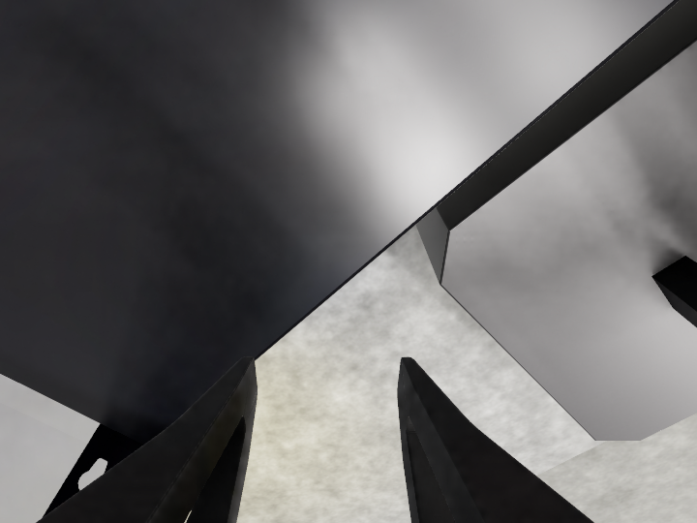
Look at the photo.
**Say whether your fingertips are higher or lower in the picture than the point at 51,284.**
lower

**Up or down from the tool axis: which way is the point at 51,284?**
down

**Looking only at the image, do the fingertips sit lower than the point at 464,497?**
no

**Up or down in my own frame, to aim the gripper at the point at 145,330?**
down

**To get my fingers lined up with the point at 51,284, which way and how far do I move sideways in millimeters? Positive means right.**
-135

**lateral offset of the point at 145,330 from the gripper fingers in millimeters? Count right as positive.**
-98

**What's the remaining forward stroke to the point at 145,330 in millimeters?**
85

